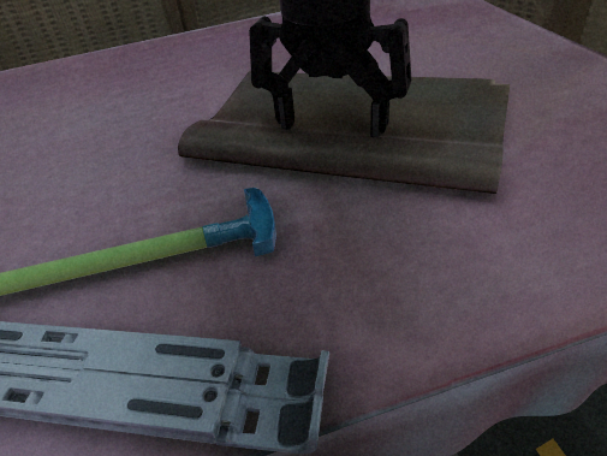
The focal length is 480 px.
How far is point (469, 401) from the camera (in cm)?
31.2
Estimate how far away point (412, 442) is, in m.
0.342
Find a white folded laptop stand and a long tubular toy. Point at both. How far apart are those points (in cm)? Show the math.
White folded laptop stand: pixel (215, 407), depth ≈ 27.2 cm
Long tubular toy: pixel (66, 268), depth ≈ 36.7 cm
Difference in the image plane ≈ 14.8 cm
Depth difference = 36.7 − 27.2 = 9.5 cm
Straight-line distance = √(difference in the image plane² + depth difference²) = √(14.8² + 9.5²) = 17.6 cm
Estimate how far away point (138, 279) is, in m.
0.377
